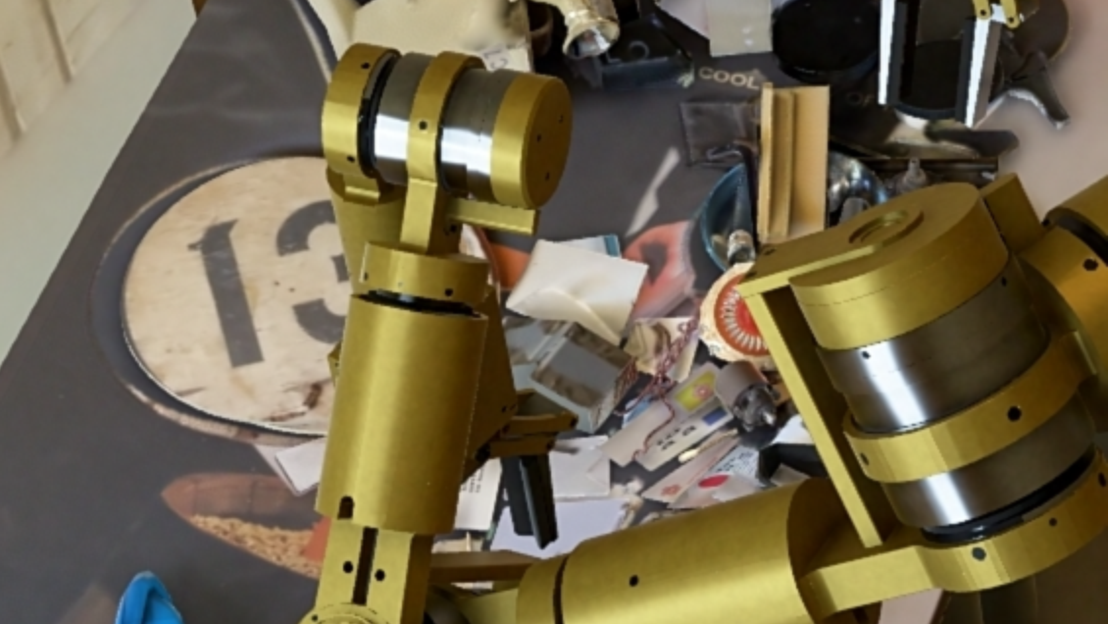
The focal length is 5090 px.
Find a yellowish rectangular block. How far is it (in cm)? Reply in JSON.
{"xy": [795, 156], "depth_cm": 310.8}
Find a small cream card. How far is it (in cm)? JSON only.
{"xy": [654, 342], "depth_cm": 305.8}
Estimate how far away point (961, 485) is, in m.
2.228
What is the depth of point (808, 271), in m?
2.244
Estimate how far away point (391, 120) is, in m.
2.363
